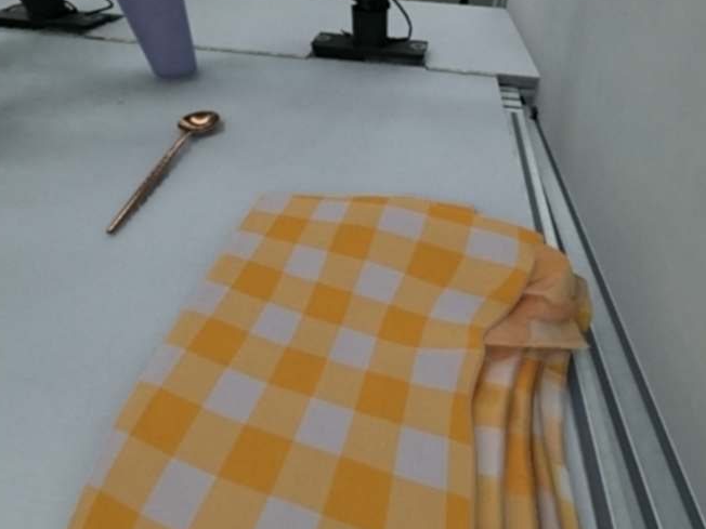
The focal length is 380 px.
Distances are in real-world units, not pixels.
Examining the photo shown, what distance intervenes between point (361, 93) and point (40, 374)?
18.22 inches

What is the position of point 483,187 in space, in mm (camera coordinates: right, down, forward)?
(144, -86, 391)

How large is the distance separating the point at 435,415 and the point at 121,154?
1.427 feet

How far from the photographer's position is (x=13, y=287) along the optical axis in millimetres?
338

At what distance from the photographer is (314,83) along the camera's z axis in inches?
22.35

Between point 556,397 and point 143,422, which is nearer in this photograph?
point 143,422

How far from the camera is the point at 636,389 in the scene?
11.54 inches

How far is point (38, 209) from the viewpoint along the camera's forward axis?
39.8cm

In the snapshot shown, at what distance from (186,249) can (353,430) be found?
0.221m

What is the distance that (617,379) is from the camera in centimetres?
30.0

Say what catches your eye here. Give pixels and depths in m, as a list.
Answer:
- purple cup [170,54]: 0.551 m
- copper spoon [201,119]: 0.493 m

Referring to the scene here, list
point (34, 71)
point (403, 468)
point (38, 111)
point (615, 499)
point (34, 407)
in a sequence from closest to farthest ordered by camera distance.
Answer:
point (403, 468), point (615, 499), point (34, 407), point (38, 111), point (34, 71)

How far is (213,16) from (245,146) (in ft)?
1.702

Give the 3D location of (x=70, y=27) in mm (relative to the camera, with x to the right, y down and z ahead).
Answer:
(-504, -439, 716)

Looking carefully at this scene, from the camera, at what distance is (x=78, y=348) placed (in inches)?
11.80

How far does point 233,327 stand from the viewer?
26.1cm

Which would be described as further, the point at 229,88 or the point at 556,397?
the point at 229,88

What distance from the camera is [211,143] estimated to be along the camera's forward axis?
46.4 centimetres
